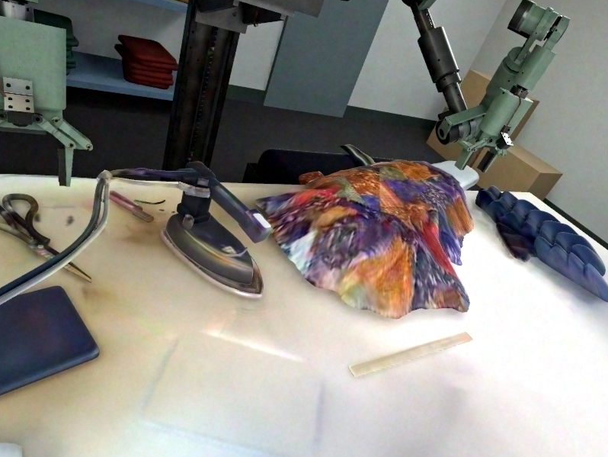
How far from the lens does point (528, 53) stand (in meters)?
0.963

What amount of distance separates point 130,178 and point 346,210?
70.39 inches

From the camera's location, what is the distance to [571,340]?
35.77 inches

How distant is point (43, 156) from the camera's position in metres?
2.213

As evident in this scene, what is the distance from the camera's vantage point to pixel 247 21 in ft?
3.778

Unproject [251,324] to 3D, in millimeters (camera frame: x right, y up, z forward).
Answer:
(-80, -147, 652)

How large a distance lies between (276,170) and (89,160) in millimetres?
1231

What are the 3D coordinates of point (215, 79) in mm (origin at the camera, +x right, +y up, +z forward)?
(-262, 440, 1310)

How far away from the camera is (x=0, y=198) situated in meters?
0.699

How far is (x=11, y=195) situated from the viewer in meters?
0.697

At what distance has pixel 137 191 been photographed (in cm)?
83.2

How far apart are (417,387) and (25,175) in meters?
0.746

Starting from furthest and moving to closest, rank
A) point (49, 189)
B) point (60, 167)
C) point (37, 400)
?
point (49, 189), point (60, 167), point (37, 400)

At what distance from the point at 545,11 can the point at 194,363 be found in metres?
0.922

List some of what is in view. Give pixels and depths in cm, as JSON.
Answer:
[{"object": "light wooden ruler", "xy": [365, 368], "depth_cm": 64.8}, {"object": "scissors", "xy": [9, 214], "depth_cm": 66.5}, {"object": "dark blue cloth", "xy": [580, 275], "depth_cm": 112.2}, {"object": "black steam iron", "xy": [235, 265], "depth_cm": 68.3}, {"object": "multicoloured patchwork garment", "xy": [349, 243], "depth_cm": 80.0}, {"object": "long thin cable", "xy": [14, 287], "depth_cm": 39.7}]

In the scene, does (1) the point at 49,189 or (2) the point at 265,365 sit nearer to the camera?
(2) the point at 265,365

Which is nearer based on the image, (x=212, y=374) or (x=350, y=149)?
(x=212, y=374)

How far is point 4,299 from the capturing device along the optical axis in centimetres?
38.4
